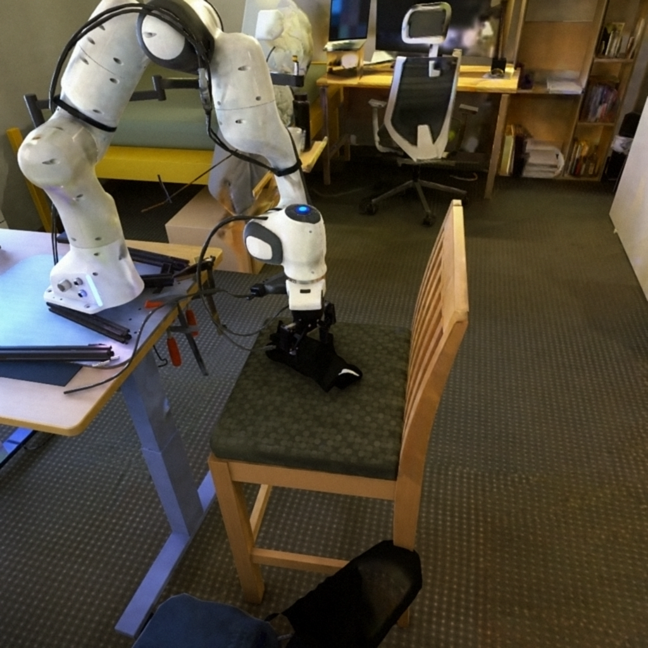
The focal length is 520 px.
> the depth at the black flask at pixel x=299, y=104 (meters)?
2.72 m
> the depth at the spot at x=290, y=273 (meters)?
1.03 m
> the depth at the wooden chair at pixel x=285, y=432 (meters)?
1.09 m
